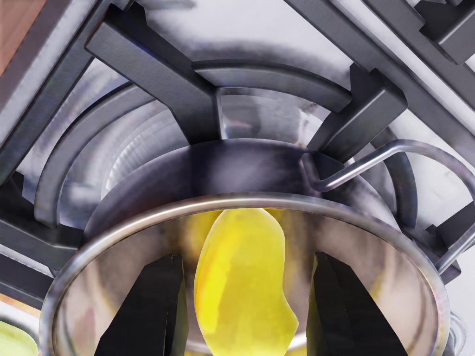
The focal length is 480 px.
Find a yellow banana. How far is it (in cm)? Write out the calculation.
Location: (240, 277)
Edges: (193, 292), (282, 278)
Size in the image = √((282 − 193)² + (292 − 278)²) = 90 px
Physical size ≈ 2.3 cm
Depth = focal length × physical size ÷ size in the image = 480 × 2.3 ÷ 90 = 12.3 cm
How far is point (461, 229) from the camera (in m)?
0.154
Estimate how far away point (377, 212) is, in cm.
10.4
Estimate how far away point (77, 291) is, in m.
0.123
